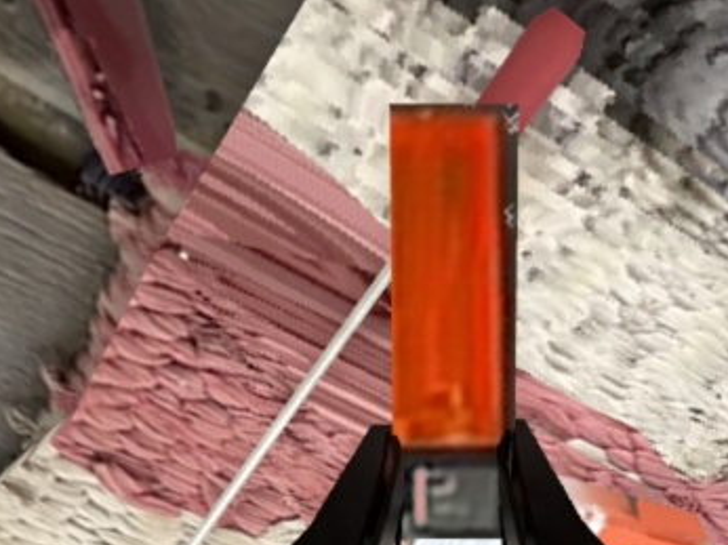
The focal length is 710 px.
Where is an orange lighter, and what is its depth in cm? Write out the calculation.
Position in the image: (468, 196)
Edges: (454, 103), (454, 538)
Apparent size = 538 - 103 = 435 px
Actual size ≈ 7.7 cm
Distance = focal length * actual size / apparent size = 710 * 7.7 / 435 = 12.6 cm
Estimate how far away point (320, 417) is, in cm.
23.4
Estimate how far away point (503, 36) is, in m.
0.18
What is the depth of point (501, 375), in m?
0.13
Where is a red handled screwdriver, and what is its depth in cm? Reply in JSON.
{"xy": [552, 38], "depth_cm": 16.9}
